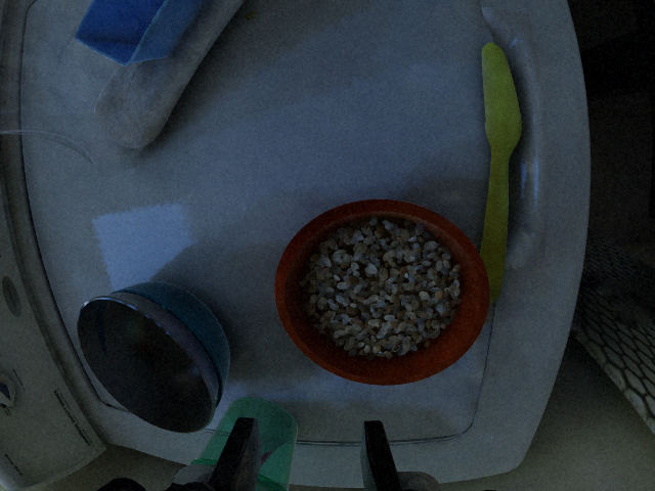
Estimate how far from the lens the steel bowl near (170, 380) is.
The picture puts the steel bowl near (170, 380) at a depth of 22.7 centimeters.
What's the spatial distance between the oats near (351, 297) and the steel bowl near (170, 380)?
In the real scene, the oats near (351, 297) and the steel bowl near (170, 380) are separated by 17.6 centimeters, point to point.
Need depth of the blue bowl near (195, 321) from the camera.
Along the camera's viewing axis, the blue bowl near (195, 321) is 18.3 centimeters out.
Depth of the long yellow-green utensil near (495, 224) from the viewer?
The camera sees the long yellow-green utensil near (495, 224) at a depth of 18.0 centimeters.
How far into the scene is the oats near (351, 297), counting from the camera?
The depth at the oats near (351, 297) is 17.5 centimeters.
What's the range from the camera to the spot at (337, 5)?
The camera sees the spot at (337, 5) at a depth of 15.4 centimeters.
Find how much deeper the spot at (154, 278) is than the spot at (256, 130) in this image.
In this image, the spot at (154, 278) is behind the spot at (256, 130) by roughly 4.0 centimeters.
